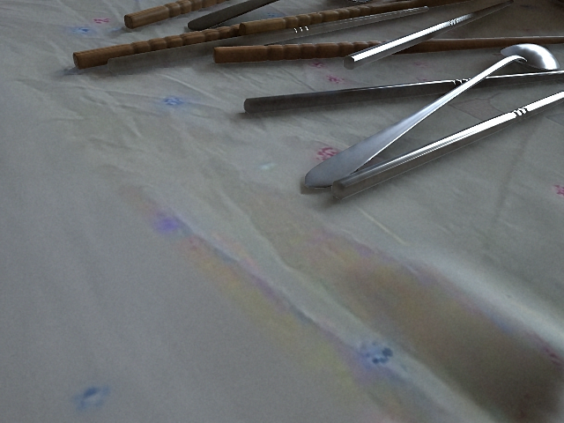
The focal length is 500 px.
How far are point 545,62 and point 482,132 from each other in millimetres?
90

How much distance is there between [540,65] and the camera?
0.878ft

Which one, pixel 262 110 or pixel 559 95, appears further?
pixel 559 95

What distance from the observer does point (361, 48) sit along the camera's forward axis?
0.273 meters

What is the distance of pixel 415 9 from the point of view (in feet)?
1.107

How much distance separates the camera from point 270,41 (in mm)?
279

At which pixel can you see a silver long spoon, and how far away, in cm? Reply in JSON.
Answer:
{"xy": [350, 162], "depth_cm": 19.0}

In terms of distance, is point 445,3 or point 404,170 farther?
point 445,3

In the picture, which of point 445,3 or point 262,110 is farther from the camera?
point 445,3

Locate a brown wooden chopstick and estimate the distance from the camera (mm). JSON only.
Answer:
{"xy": [268, 55], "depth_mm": 258}

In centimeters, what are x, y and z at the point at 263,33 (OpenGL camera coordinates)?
(-1.0, 9.8, -27.5)

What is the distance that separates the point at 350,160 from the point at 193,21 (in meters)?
0.155

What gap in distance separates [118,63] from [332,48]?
0.110 meters

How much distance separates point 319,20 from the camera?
29.7 centimetres

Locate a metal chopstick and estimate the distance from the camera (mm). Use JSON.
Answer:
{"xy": [428, 89], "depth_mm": 244}

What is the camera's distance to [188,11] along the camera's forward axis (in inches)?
11.94

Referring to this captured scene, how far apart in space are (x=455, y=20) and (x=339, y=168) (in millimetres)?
180

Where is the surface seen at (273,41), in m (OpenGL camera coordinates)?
(-0.005, 0.095, -0.280)

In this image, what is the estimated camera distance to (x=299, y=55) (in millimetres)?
263

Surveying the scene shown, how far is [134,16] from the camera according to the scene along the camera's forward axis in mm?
275
